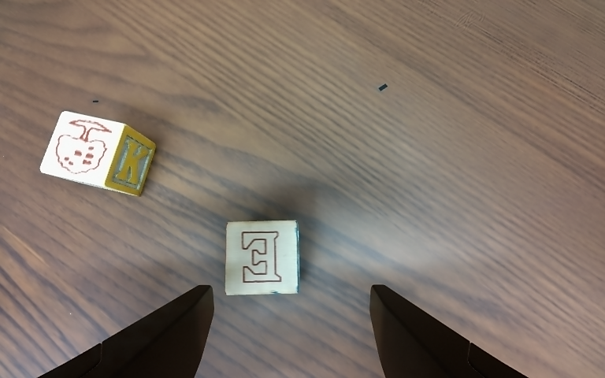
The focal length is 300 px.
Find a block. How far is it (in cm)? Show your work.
Location: (276, 246)
Edge pixels: (225, 258), (299, 256)
Span in the image = sqrt((299 - 225)^2 + (258 - 256)^2) = 74 px
True span: about 3.0 cm
Depth = focal length * true span / span in the image = 300 * 3.0 / 74 = 12.2 cm
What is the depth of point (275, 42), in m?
0.174
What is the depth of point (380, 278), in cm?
15.0
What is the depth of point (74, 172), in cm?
13.0
